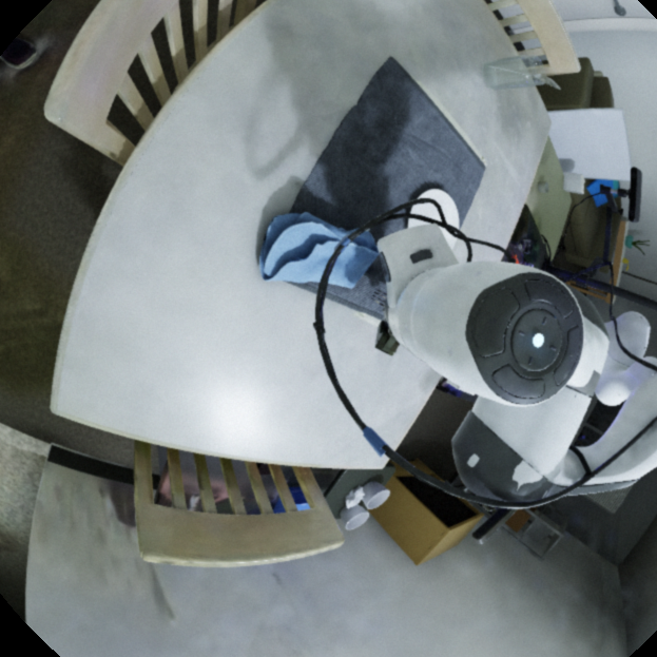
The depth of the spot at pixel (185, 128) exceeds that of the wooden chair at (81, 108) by 0.125 meters.
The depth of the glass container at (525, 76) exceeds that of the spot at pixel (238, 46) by 0.104 meters.
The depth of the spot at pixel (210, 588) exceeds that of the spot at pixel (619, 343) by 0.363 meters.
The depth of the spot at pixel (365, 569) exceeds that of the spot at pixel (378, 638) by 0.454 meters.
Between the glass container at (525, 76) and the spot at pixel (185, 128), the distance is 0.634 meters.
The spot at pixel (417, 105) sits 0.403 meters from the camera.
